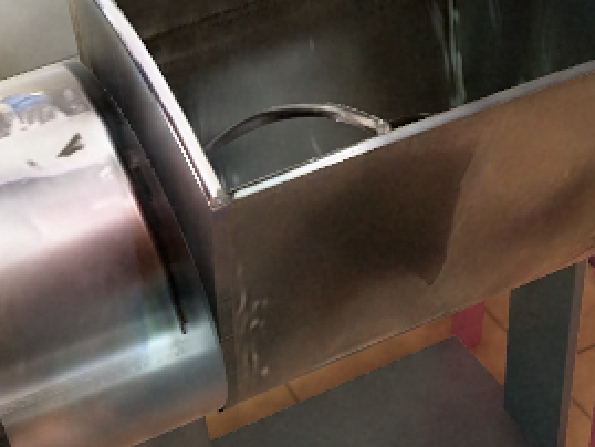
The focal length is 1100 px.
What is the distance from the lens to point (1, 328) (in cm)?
72.7

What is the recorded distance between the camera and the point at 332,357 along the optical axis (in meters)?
0.916

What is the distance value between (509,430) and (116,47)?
77.0cm

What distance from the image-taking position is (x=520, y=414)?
1337 mm

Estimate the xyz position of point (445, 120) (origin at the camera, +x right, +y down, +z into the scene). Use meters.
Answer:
(0.092, -0.065, 0.713)

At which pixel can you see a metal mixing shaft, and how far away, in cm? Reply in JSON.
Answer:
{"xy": [324, 109], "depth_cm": 92.3}

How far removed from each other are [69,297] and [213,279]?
0.099 m

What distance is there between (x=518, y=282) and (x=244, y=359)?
0.266 m

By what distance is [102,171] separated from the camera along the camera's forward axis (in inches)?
30.47

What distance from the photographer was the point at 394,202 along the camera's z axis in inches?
30.41

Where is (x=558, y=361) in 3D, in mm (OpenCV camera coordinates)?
(272, 145, 1208)

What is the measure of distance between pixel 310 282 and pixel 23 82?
278 millimetres

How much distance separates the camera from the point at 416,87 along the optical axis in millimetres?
1126

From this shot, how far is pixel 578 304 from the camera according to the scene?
1.144 meters

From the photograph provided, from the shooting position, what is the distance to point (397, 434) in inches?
53.31
